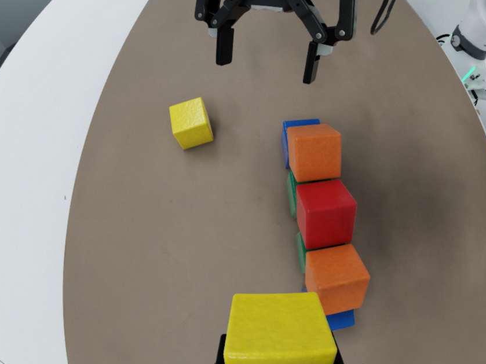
Does the red block at (332, 227) lie closer than 3.3 in to the tips of the claw? Yes or no?
no
How far past the fingertips, in the pointing direction, is the orange block at (307, 150)? A rough figure will do.
5 in
Operator question: is the orange block at (307, 150) to the gripper's left in this view? Yes or no?
no
Homework: given the wrist camera view, must the robot's hand move up or down to point directly at the orange block at (307, 150)?
up
